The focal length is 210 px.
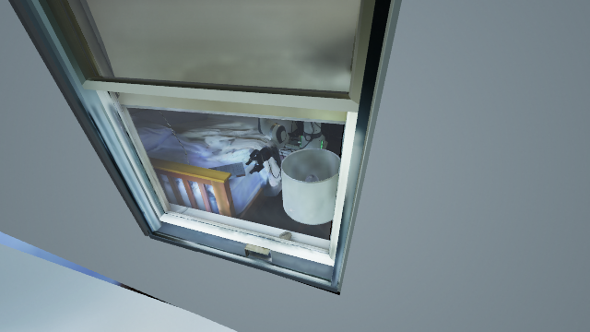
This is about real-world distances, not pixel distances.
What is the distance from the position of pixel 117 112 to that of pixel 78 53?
19.5cm

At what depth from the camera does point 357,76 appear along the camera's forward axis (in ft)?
1.45

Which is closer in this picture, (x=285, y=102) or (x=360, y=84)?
(x=360, y=84)

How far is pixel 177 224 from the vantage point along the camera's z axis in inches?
40.79

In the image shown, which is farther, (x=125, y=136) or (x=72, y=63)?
(x=125, y=136)

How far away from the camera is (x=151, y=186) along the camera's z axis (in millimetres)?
942

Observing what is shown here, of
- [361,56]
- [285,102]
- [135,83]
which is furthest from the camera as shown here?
[135,83]

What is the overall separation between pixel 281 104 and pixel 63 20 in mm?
669

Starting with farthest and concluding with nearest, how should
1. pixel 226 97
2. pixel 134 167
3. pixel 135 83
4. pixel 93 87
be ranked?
pixel 134 167 → pixel 93 87 → pixel 135 83 → pixel 226 97

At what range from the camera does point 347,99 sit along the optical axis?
1.548ft

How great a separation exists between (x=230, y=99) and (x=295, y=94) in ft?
0.58

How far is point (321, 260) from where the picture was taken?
0.86m

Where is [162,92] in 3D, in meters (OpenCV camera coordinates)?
(-0.378, -0.209, 0.606)

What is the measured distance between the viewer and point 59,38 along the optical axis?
0.61 meters

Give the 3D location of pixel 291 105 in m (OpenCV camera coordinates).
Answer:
(-0.008, -0.147, 0.516)

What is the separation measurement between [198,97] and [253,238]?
60.6cm

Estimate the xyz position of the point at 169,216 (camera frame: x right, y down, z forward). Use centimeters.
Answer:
(-60.6, 24.2, 102.3)

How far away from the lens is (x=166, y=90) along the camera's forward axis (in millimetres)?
599

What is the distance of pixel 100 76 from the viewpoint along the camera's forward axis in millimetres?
728

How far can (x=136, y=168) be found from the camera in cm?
89.1

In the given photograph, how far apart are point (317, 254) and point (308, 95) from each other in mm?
626

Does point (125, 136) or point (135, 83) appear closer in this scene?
point (135, 83)

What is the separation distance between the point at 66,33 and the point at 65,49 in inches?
1.84
